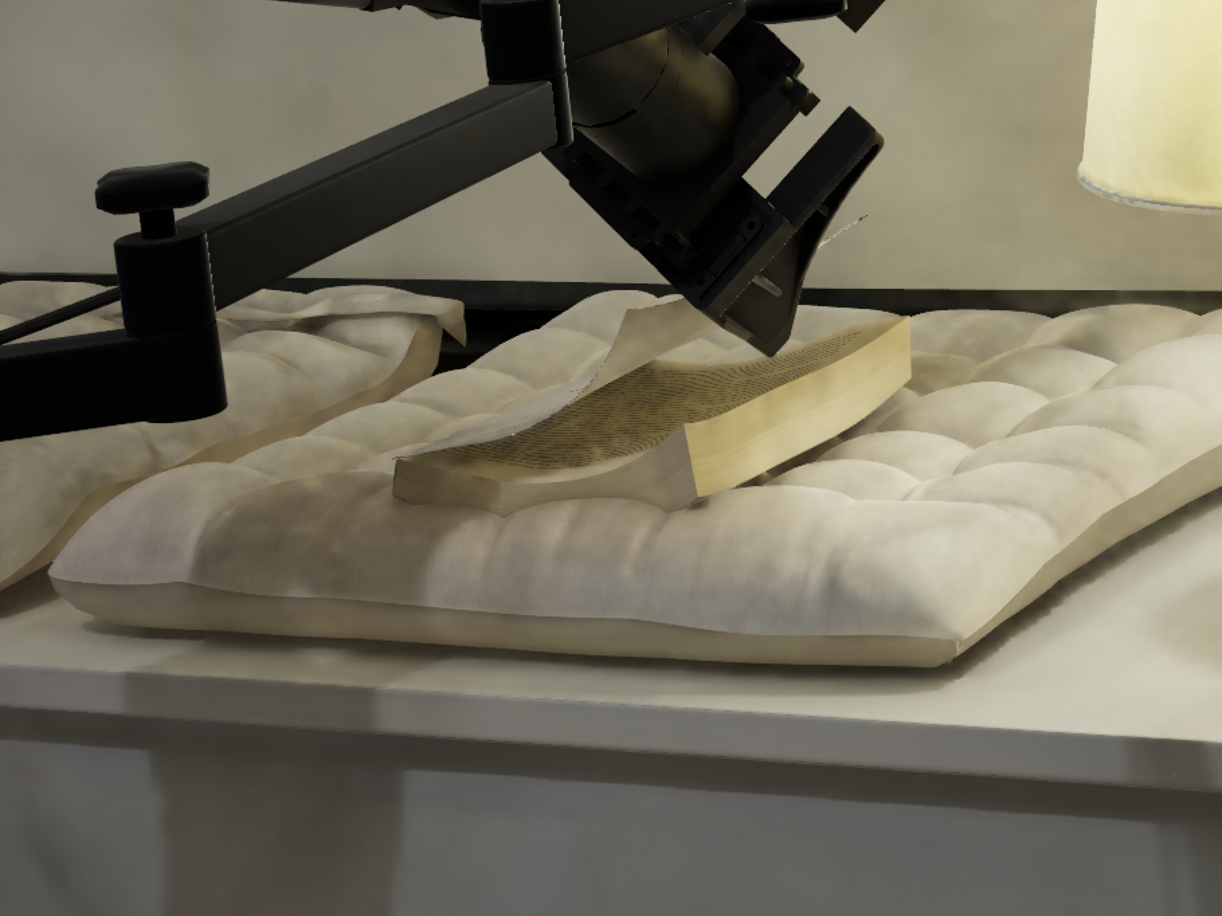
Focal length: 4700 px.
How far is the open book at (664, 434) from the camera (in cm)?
189.0
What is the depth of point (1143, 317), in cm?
212.9
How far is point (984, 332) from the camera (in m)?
2.157
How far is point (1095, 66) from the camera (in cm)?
180.1
